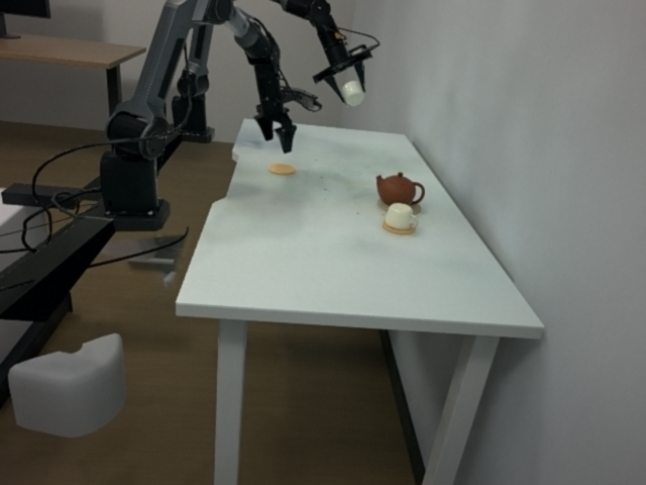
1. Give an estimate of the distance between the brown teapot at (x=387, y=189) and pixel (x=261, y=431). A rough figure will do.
84 cm
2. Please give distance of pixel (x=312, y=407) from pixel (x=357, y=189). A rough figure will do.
75 cm
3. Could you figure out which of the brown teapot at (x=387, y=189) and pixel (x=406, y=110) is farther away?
pixel (x=406, y=110)
